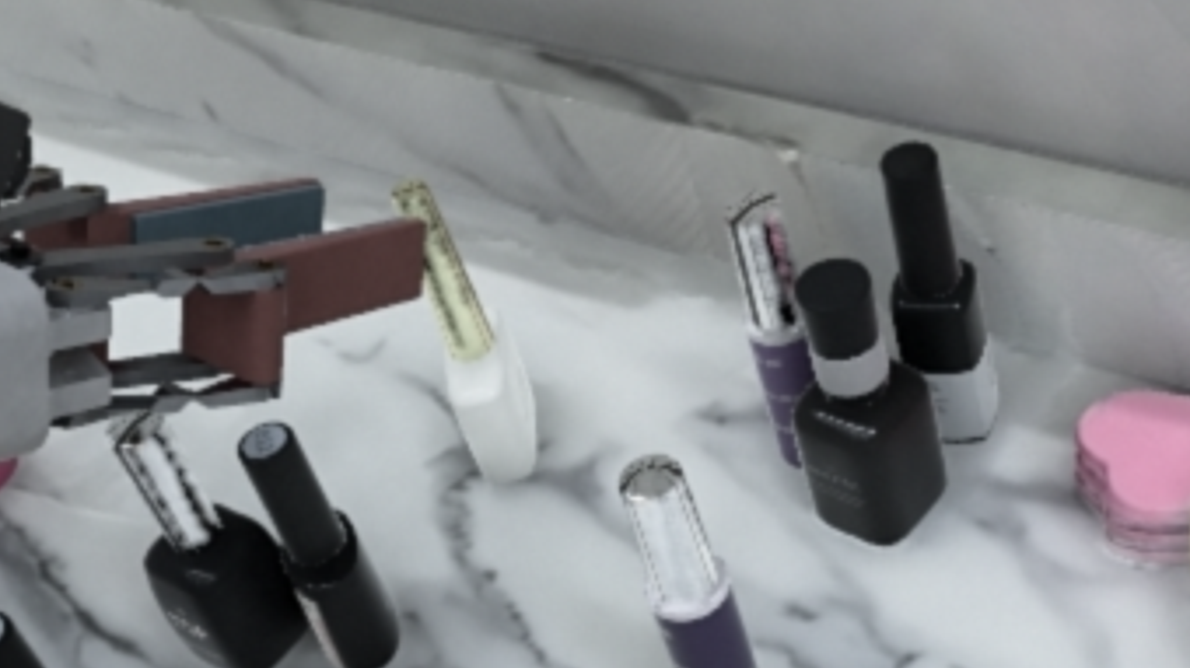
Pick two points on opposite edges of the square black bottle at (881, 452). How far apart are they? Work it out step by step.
Real span ≈ 3.7 cm
Edges: (805, 472), (941, 438)
Span in the image = √((941 − 805)² + (472 − 438)²) = 140 px
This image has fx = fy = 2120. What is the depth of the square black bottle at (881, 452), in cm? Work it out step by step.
Depth = focal length × real span ÷ span in the image = 2120 × 3.7 ÷ 140 = 56.0 cm
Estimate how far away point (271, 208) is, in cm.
54.7
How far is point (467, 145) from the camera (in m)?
0.696
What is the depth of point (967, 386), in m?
0.566
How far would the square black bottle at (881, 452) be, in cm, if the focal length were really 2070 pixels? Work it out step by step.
Depth = focal length × real span ÷ span in the image = 2070 × 3.7 ÷ 140 = 54.7 cm
